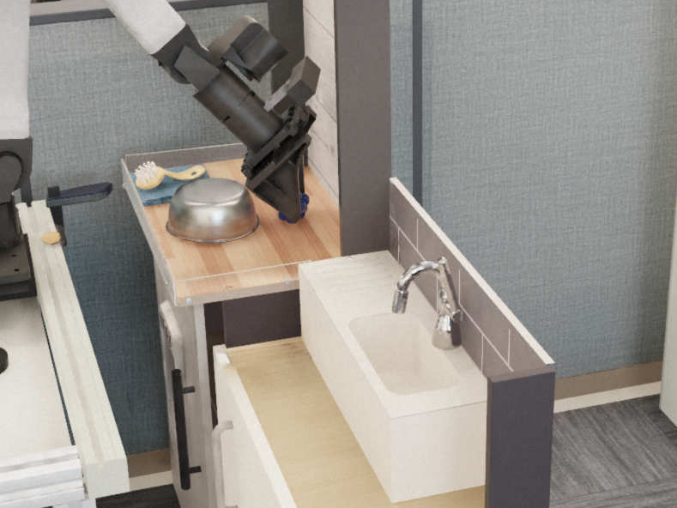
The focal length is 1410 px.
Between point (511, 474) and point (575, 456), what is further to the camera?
point (575, 456)

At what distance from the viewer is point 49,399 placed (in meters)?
1.528

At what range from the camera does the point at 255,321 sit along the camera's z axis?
167.7cm

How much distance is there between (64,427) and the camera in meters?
1.477

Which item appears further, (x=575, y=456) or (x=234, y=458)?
(x=575, y=456)

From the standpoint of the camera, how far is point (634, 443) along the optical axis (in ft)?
7.438

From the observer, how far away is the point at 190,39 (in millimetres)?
1669

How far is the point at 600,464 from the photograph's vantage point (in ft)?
7.271

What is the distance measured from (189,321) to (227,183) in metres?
0.199

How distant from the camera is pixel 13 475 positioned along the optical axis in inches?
52.43

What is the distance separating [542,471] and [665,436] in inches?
41.54

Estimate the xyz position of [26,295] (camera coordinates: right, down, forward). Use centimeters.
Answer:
(-36.5, 4.9, 165.5)

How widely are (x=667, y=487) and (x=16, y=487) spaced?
115.9 cm

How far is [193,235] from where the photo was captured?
1.758 metres

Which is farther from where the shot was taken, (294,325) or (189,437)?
(189,437)

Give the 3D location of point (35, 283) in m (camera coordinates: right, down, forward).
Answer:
(-0.353, 0.034, 1.652)

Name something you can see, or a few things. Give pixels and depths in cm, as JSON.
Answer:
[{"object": "yellow brush", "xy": [145, 181], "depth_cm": 188.9}, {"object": "cupboard door", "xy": [239, 444], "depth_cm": 159.0}, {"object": "silver metal container", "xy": [214, 200], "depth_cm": 175.6}]

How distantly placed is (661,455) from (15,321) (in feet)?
3.529
